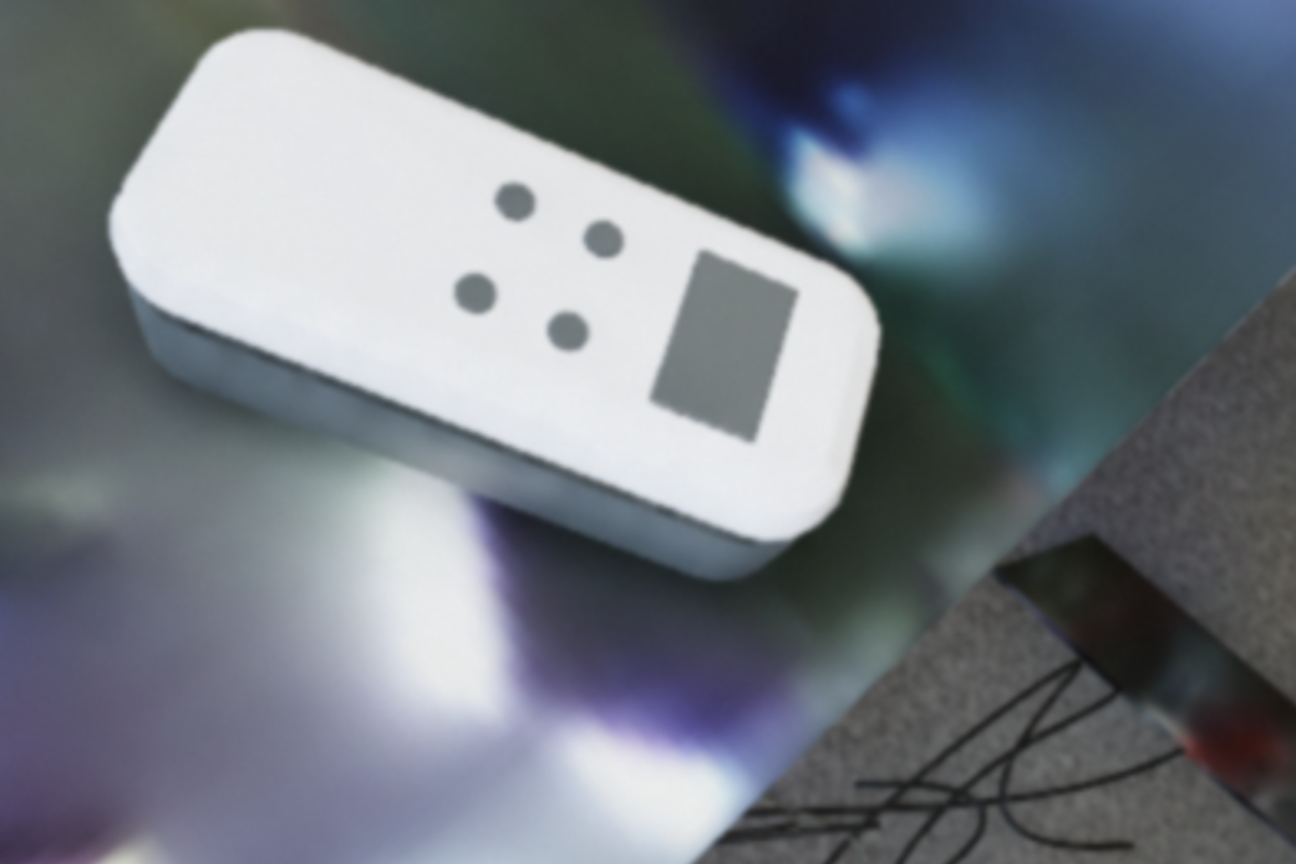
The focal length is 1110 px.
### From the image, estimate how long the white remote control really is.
0.077m

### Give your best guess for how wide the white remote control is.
0.038m

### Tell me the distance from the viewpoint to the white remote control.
0.112m

